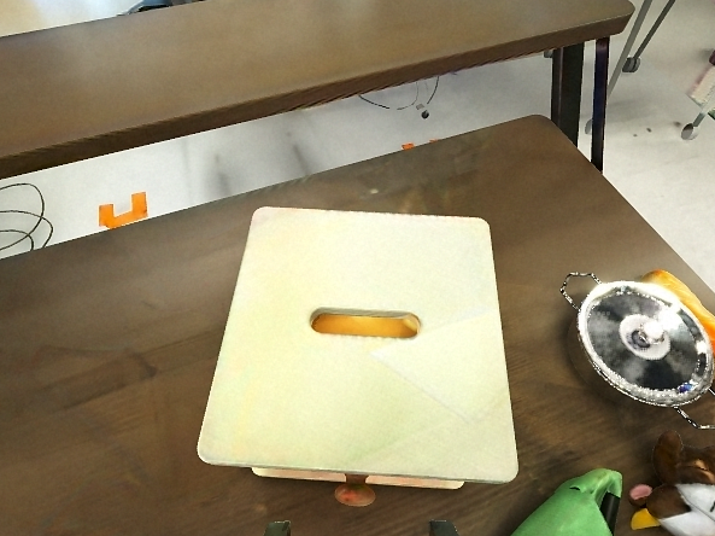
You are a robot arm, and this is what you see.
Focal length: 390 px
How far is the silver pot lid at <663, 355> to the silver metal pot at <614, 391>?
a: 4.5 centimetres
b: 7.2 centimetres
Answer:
a
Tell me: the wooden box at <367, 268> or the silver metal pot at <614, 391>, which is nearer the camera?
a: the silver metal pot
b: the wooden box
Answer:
b
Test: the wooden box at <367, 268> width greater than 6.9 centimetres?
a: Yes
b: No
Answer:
a
